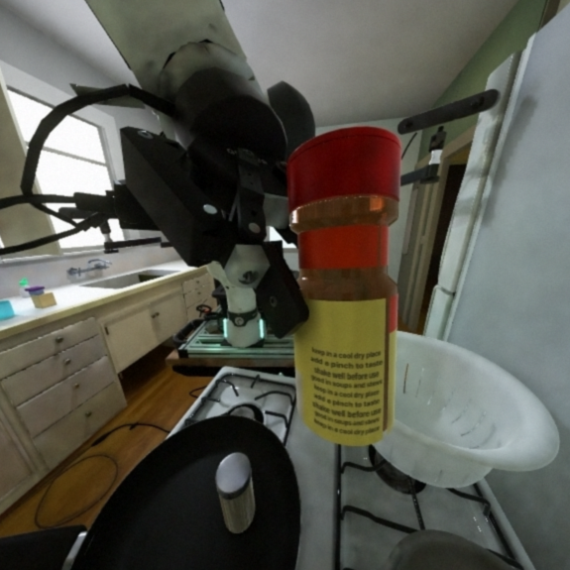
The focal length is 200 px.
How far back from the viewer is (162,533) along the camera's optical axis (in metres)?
0.263

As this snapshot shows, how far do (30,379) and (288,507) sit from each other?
1544mm

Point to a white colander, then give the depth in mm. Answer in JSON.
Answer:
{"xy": [427, 450], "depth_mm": 246}

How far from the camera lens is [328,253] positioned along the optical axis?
0.070m

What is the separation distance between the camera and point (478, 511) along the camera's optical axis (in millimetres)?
303

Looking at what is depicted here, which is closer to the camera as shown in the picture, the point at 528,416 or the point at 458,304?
the point at 528,416

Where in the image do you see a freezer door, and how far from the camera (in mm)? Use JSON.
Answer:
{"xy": [486, 133], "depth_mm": 434}

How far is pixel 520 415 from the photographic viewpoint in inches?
10.16

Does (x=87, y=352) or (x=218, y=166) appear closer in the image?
(x=218, y=166)

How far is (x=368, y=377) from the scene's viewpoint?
0.227ft

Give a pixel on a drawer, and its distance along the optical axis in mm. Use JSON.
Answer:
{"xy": [2, 364], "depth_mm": 942}

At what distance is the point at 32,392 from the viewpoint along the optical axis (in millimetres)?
1039

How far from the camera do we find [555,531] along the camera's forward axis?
10.36 inches

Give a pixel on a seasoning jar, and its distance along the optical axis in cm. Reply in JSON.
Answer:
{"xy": [363, 338], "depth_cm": 6.7}

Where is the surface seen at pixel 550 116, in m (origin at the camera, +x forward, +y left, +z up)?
(0.307, -0.420, 0.266)

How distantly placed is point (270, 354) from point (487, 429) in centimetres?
59.2

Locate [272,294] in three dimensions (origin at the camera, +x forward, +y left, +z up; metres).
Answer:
(0.082, 0.005, -0.004)

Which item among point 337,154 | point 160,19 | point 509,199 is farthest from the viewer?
point 509,199

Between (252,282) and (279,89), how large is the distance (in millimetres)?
280

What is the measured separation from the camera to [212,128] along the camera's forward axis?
0.383ft

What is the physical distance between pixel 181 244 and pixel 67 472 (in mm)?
1951
